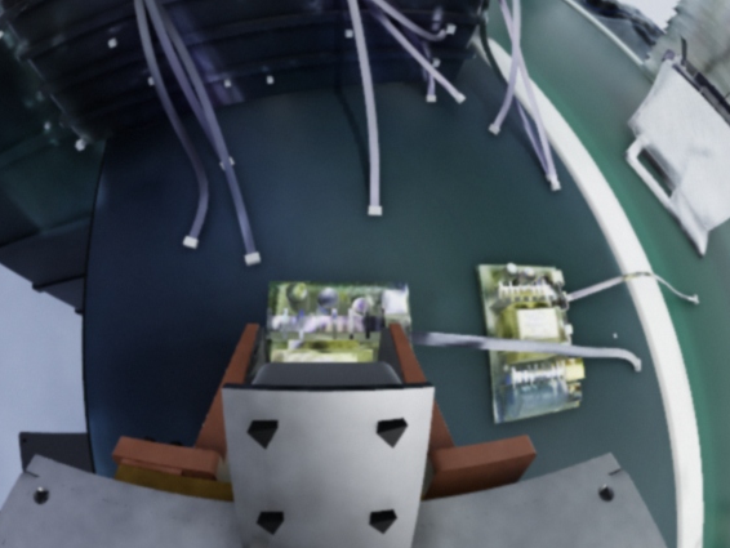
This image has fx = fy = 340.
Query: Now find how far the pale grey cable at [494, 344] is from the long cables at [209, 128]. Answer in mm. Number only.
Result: 228
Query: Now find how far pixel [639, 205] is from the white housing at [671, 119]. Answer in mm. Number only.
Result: 125
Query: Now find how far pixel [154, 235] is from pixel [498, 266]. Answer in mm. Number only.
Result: 247
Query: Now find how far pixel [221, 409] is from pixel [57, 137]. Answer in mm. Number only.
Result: 412
